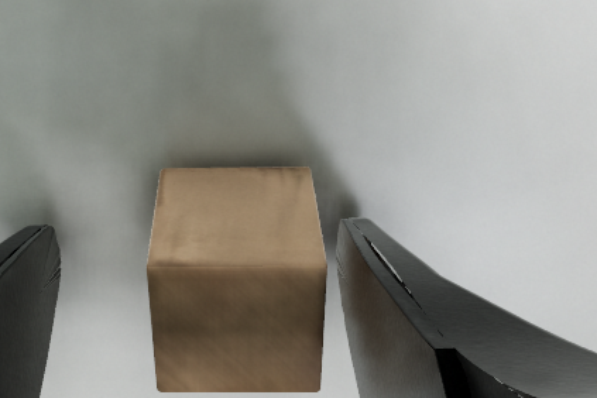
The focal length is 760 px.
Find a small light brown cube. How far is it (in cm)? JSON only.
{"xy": [202, 254], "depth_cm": 12.4}
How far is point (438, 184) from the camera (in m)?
0.148
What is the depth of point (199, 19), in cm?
13.4
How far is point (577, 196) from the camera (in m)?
0.149
